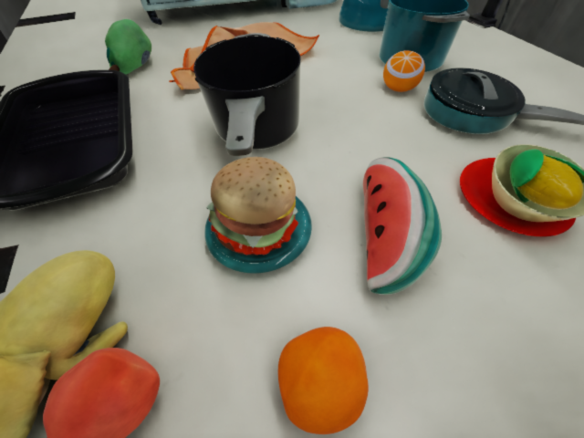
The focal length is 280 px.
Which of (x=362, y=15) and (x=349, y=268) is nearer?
(x=349, y=268)

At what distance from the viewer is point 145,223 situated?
0.903 feet

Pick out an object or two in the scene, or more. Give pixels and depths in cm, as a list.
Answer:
- hamburger toy [244, 202]: 20.2 cm
- black baking tray [89, 121]: 37.3 cm
- orange fruit toy [307, 391]: 15.3 cm
- black pot [259, 72]: 36.5 cm
- watermelon slice toy [393, 183]: 24.4 cm
- frying pan [464, 123]: 34.4 cm

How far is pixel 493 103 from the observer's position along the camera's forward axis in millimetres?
335

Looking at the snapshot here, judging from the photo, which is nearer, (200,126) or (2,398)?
(2,398)

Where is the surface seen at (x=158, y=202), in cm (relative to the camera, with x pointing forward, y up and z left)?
(29.2, 1.7, 13.8)

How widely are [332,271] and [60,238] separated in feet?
0.83

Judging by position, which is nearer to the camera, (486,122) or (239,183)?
(239,183)

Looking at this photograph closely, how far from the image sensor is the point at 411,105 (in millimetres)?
400

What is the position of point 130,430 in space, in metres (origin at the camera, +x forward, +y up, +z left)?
(0.161, -0.120, 0.092)

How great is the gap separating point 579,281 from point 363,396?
0.22m

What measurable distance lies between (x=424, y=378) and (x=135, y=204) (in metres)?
0.29

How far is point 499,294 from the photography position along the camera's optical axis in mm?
229

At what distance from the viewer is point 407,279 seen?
8.18 inches

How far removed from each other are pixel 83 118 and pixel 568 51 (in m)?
0.86

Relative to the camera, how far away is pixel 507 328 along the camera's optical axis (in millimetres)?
212

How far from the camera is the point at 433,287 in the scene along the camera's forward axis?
0.764 feet

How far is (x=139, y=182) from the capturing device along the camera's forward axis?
1.013ft
